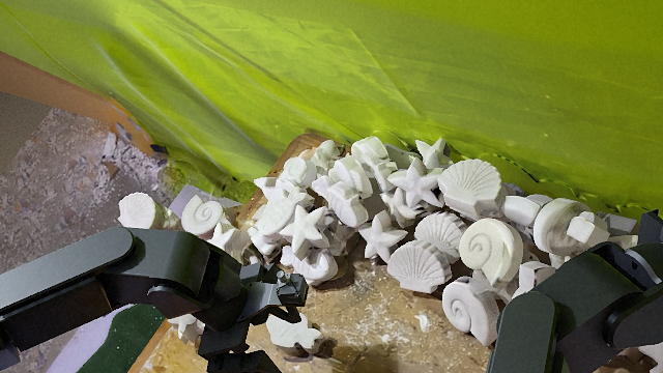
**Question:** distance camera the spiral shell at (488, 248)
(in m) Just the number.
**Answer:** 1.19

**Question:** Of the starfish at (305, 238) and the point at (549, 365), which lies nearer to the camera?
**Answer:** point at (549, 365)

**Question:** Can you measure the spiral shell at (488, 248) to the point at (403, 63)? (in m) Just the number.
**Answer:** 0.22

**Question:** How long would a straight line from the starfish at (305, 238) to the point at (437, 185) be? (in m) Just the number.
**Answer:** 0.17

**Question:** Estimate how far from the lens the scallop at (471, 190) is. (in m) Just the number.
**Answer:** 1.20

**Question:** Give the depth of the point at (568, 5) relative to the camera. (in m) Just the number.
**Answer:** 0.84

